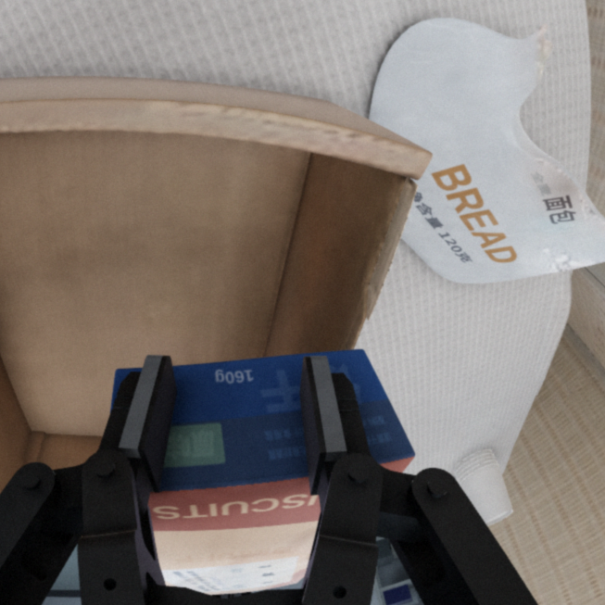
Q: Give me the direct distance from the bread package seen at column 454, row 64 to point column 426, row 81.
A) 3.1 cm
B) 2.0 cm
C) 4.6 cm
A: B)
Q: Give me the direct distance from point column 298, row 255 to point column 517, row 245.
A) 16.0 cm
B) 8.0 cm
A: A)
Q: Give me the direct distance from point column 353, row 337 to point column 495, row 484.
A) 73.4 cm
B) 52.1 cm
A: B)
